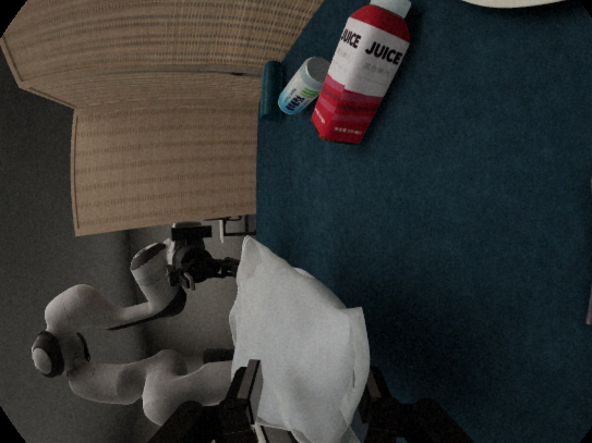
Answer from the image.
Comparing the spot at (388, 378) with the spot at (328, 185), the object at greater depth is the spot at (328, 185).
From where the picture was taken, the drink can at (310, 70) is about thirteen inches away.
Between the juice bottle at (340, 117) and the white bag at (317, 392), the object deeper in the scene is the juice bottle.
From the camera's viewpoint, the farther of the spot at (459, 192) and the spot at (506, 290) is the spot at (459, 192).
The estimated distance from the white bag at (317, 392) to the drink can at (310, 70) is fifteen inches.
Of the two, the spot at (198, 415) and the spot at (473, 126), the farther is the spot at (473, 126).
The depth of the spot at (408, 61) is eight inches.
